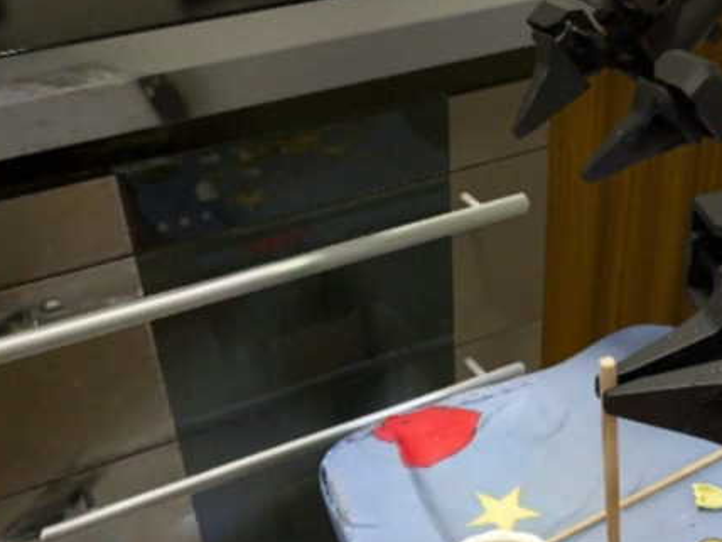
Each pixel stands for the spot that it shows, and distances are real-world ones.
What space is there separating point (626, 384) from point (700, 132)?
0.307 meters

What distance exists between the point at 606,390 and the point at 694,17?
1.186 ft

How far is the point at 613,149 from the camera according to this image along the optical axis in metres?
0.634

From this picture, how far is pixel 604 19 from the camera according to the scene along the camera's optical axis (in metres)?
0.673

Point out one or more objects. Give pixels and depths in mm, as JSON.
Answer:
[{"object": "single wooden stick", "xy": [641, 495], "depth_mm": 750}, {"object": "wooden chopstick", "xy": [611, 446], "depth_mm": 410}]

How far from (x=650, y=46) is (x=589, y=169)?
0.302ft

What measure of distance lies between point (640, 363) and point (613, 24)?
34.7cm

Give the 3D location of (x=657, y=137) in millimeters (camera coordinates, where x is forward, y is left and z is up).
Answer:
(639, -199, 90)

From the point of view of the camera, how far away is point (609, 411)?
1.287ft

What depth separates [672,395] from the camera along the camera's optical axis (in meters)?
0.381

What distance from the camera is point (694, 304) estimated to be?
47.5 cm

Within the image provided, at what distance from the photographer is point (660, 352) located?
0.396 metres

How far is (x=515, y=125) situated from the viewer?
0.715 meters

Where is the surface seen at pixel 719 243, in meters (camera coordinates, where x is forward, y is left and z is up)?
(0.459, -0.175, 0.013)

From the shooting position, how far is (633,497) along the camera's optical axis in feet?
2.454
